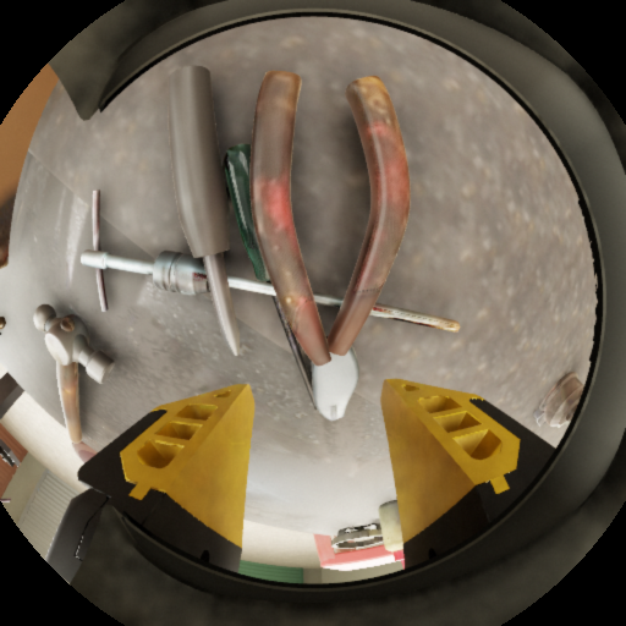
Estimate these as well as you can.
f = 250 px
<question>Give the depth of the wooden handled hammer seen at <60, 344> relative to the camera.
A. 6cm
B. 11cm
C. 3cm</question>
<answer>B</answer>
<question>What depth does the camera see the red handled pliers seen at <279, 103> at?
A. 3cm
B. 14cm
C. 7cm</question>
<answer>C</answer>
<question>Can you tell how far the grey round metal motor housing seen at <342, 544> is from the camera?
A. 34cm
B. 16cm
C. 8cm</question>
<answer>A</answer>
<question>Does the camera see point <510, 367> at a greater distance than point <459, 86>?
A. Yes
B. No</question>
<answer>A</answer>
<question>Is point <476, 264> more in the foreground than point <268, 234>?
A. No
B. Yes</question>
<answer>A</answer>
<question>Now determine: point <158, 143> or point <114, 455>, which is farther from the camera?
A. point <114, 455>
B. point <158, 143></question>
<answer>B</answer>
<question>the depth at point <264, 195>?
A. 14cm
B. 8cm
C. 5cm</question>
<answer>B</answer>
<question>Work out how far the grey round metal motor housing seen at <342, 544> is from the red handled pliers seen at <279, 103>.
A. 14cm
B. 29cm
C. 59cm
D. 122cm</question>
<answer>C</answer>
